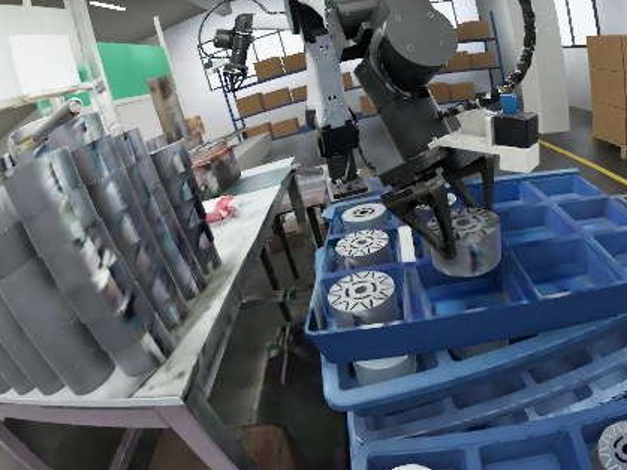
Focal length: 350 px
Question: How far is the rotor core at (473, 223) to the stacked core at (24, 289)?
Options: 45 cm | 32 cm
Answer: 45 cm

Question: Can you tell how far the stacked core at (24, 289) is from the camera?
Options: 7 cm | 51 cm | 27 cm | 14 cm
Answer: 27 cm

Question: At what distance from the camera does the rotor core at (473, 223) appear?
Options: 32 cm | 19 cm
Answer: 32 cm

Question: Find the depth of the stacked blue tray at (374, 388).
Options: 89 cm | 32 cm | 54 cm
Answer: 32 cm

